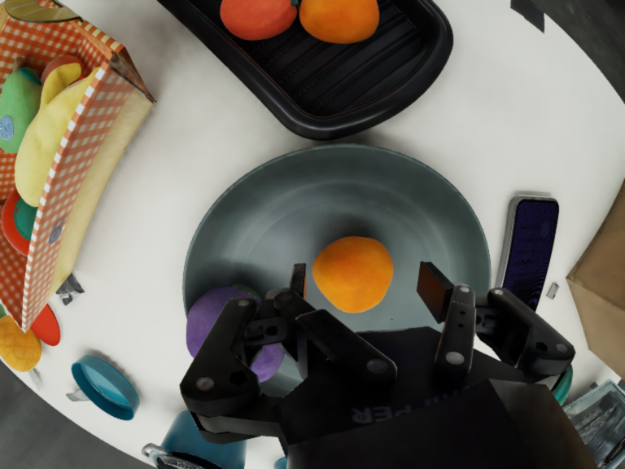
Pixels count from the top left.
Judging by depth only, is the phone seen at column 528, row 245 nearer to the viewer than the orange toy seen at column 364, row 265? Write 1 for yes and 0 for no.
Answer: 0
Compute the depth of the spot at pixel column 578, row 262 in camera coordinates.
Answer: 0.221m
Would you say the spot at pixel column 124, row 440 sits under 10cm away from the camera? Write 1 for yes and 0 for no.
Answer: 0
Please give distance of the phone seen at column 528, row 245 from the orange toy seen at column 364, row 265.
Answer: 0.179m
